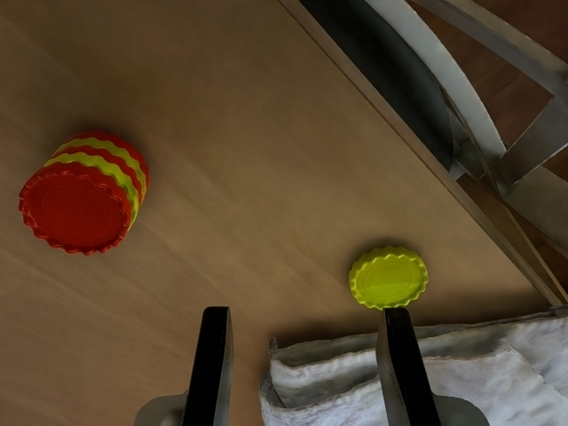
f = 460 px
**What's the remaining forward stroke to the red disc near (103, 217)? Round it.**
2 centimeters.

**hand lined up w/ the yellow disc near (376, 287) to within 3 centimeters? Return a boolean.**
False

**left/right distance from the fingertips to the red disc near (103, 217)
Round it.**
Left 6 centimeters.

**Check: the point at (3, 280) lies to the left of the end effector? Return a boolean.**
True

**Work out how far left or right the point at (475, 295) is from the claw. Round it.**
Right 8 centimeters.

**Left or right of the claw is the point at (42, 409)?**
Left.

**tcp to the yellow disc near (376, 287) along the approach axis, how far
Round it.**
5 centimeters.

